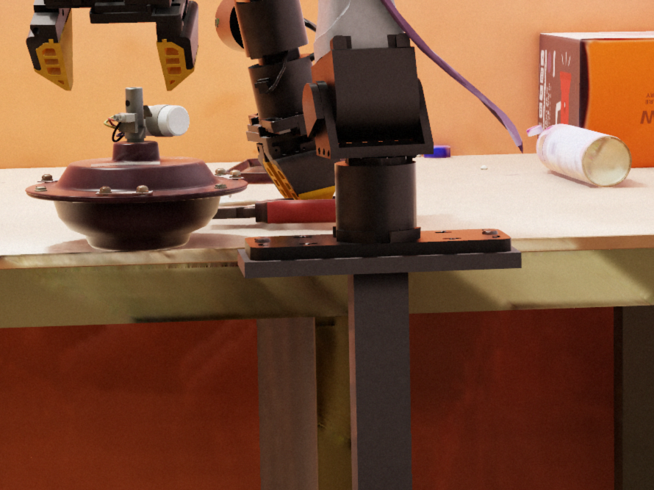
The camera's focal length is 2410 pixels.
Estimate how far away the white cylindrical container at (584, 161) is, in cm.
250.5
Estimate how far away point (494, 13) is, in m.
2.782
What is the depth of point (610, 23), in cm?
279.6
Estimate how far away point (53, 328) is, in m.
2.785
